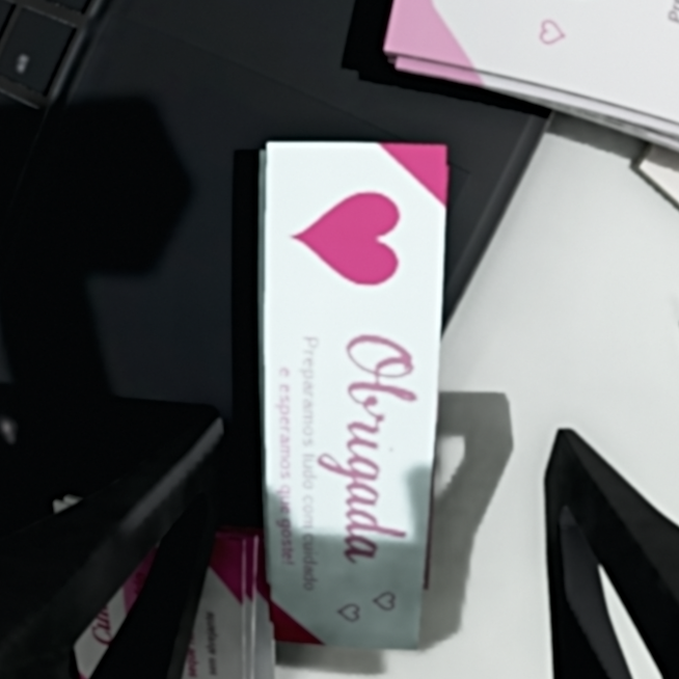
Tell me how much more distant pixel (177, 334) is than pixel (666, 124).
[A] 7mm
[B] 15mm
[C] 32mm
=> [C] 32mm
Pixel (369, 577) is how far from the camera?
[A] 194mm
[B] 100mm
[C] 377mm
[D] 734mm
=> [B] 100mm
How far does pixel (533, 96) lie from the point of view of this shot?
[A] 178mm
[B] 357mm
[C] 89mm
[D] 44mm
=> [C] 89mm
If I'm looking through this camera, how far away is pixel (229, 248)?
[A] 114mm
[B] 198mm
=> [A] 114mm
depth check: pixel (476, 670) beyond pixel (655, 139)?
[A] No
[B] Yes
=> [B] Yes
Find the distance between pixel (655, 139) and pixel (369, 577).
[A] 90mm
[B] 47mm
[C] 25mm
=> [A] 90mm
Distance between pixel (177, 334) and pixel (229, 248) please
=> 20mm
